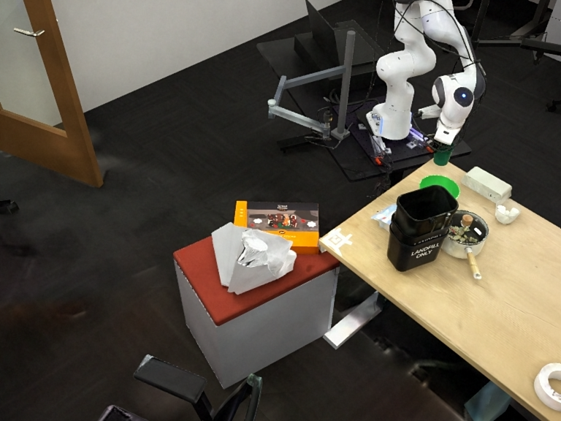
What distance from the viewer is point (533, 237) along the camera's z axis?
6.993ft

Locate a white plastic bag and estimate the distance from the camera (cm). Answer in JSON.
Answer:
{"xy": [256, 249], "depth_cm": 196.3}

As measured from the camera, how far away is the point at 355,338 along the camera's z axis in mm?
2663

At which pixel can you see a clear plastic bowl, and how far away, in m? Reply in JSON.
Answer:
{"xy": [501, 218], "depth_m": 2.148}

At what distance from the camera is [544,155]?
3.631 m

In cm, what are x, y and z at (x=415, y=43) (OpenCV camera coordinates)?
(52.5, -65.0, 219.7)

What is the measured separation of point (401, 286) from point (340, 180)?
1.544m

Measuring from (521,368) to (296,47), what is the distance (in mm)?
1988

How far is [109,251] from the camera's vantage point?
3.015 m

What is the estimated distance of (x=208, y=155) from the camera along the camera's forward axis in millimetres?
3583

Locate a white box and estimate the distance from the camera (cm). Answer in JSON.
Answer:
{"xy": [490, 184], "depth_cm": 224.7}

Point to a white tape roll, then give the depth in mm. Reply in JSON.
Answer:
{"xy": [551, 372], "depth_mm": 1691}

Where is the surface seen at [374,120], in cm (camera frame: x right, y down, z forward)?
(42.5, -40.5, 255.3)

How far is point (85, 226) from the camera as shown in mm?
3137

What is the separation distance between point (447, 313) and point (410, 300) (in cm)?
12.8

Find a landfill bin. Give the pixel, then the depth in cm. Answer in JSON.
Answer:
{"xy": [410, 210], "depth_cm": 193.3}

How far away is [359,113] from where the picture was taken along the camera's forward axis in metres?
2.610

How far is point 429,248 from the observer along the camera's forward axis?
1.934 meters

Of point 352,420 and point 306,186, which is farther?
point 306,186

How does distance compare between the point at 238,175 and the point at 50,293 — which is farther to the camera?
the point at 238,175

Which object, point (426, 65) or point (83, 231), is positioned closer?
point (426, 65)

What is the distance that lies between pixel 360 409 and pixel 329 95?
4.863 ft
